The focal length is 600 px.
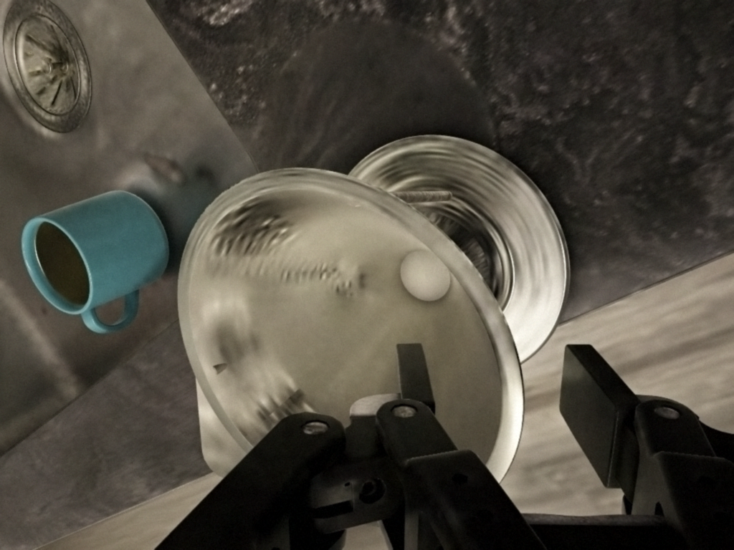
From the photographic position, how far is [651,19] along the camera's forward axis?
0.563 ft

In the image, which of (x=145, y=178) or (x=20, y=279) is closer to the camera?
(x=145, y=178)

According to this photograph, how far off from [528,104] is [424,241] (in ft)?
0.286

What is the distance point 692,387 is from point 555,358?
0.792 feet

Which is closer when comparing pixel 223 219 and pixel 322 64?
pixel 223 219

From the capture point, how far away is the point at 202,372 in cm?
19.3

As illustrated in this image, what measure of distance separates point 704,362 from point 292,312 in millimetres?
1047

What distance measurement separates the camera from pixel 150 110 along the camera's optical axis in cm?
48.1

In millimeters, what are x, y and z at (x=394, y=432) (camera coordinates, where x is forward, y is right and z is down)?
(115, 5, 31)

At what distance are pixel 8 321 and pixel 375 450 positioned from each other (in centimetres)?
67.4

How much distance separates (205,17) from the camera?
24.5 centimetres

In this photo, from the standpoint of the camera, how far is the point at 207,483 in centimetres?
192.5

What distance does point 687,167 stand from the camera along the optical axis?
18.1 centimetres

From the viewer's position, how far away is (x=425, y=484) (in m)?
0.094

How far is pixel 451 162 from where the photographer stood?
21.0cm

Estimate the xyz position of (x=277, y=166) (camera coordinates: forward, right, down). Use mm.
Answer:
(255, -39, -47)

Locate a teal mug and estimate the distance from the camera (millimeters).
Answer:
[59, 242], 505 millimeters

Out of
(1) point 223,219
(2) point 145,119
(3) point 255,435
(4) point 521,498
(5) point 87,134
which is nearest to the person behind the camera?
(1) point 223,219
